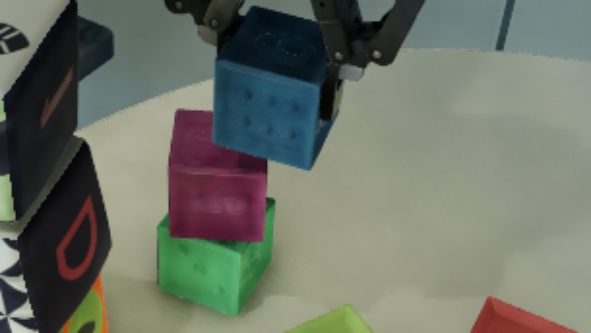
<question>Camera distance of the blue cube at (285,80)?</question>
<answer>18.6 in</answer>
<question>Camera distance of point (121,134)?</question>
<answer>28.7 in</answer>
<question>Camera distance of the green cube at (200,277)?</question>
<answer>23.6 in</answer>
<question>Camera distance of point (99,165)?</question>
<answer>27.6 in</answer>
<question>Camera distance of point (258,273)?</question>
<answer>24.7 in</answer>
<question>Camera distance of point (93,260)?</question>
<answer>19.5 in</answer>
